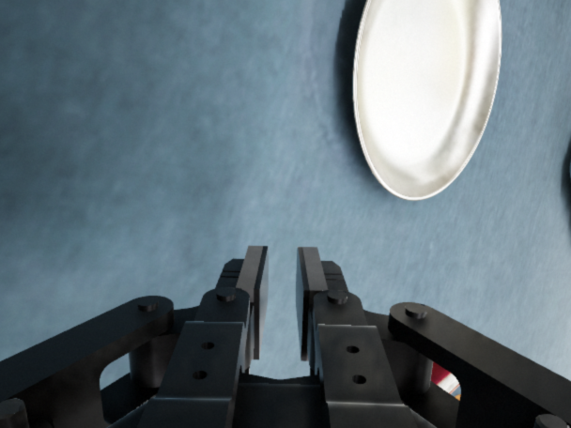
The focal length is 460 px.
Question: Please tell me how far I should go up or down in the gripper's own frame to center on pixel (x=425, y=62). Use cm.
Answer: 7 up

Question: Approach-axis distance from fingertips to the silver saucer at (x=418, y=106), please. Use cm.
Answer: 13

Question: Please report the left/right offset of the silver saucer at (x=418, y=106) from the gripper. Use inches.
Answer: 3 right

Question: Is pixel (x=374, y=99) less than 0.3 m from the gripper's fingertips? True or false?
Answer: true

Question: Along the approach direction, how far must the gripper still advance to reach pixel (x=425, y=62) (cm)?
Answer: 14

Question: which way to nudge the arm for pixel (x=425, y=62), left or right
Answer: right

